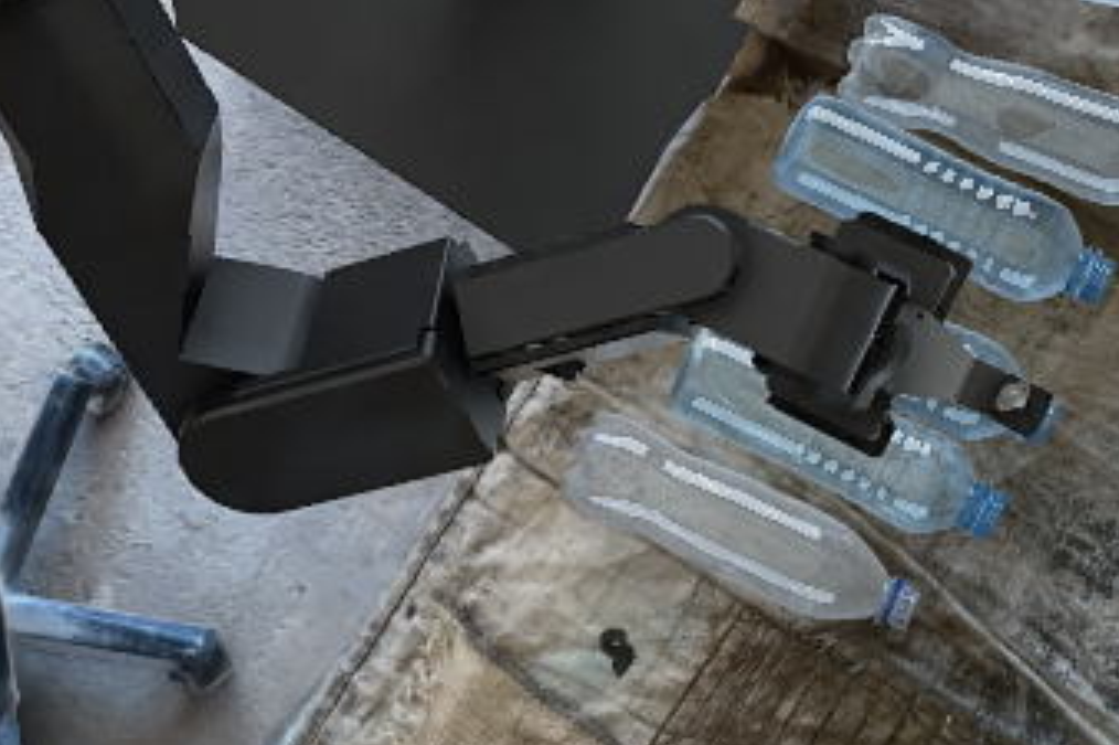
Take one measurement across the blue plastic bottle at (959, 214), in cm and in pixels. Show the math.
Real span ≈ 19.9 cm
Edge pixels: (788, 133), (1105, 284)
Span in the image = √((1105 − 788)² + (284 − 133)²) = 351 px
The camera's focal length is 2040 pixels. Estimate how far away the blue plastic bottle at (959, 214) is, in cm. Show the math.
Depth = focal length × real span ÷ span in the image = 2040 × 19.9 ÷ 351 = 115.7 cm
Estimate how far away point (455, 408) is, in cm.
102.7
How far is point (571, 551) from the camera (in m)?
1.284
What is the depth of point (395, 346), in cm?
102.2
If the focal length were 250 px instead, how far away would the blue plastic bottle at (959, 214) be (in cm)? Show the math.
Depth = focal length × real span ÷ span in the image = 250 × 19.9 ÷ 351 = 14.2 cm
